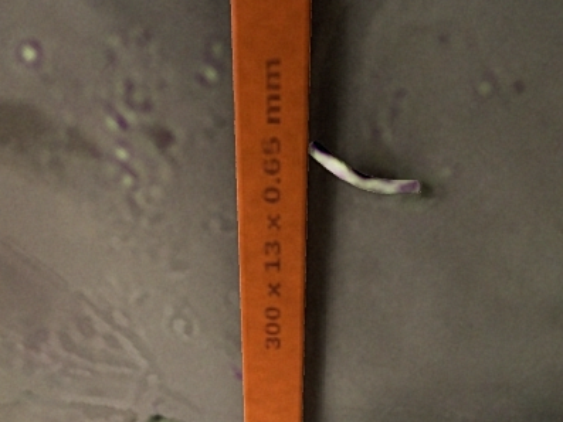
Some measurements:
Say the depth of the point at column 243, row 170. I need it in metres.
It's 0.103 meters away.
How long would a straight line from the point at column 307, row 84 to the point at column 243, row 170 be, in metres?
Roughly 0.021 meters in a straight line.
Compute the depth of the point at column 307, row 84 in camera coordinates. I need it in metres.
0.098 meters.
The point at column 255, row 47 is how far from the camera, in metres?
Somewhere near 0.097 meters.
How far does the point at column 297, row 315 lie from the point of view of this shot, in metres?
0.112 meters or so.
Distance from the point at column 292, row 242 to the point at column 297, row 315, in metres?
Roughly 0.018 meters in a straight line.
